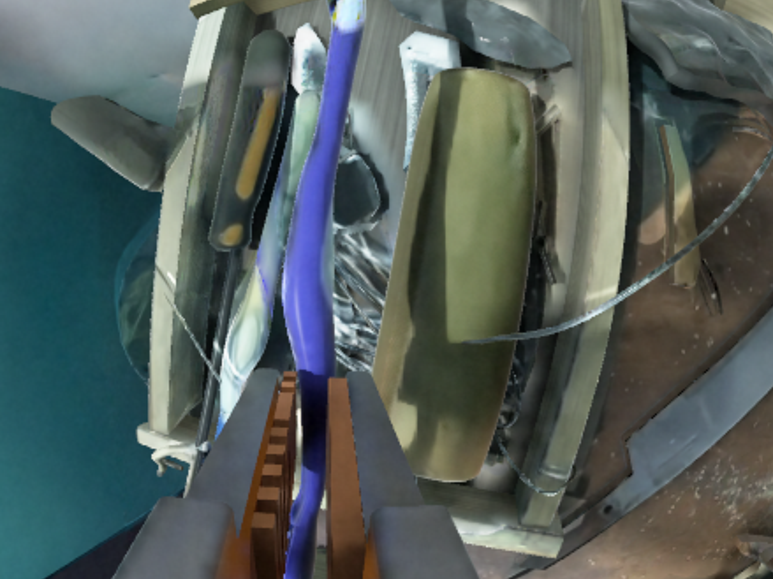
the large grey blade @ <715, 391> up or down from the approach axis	down
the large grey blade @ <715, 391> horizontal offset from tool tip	14.4 cm to the right
